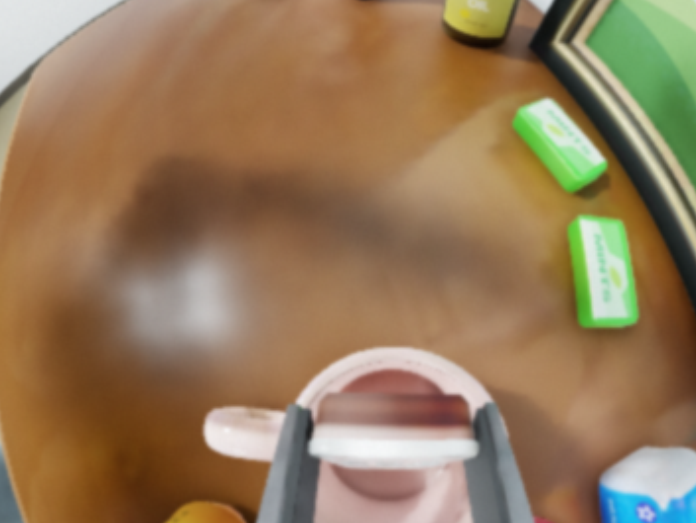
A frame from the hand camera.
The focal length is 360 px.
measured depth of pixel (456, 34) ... 12.2 inches.
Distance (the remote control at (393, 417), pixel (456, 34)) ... 14.4 inches.
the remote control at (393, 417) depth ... 3.7 inches.
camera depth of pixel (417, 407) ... 3.7 inches.
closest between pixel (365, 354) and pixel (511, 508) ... Pixel (511, 508).
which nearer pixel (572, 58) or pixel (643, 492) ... Pixel (643, 492).
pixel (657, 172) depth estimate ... 8.7 inches.
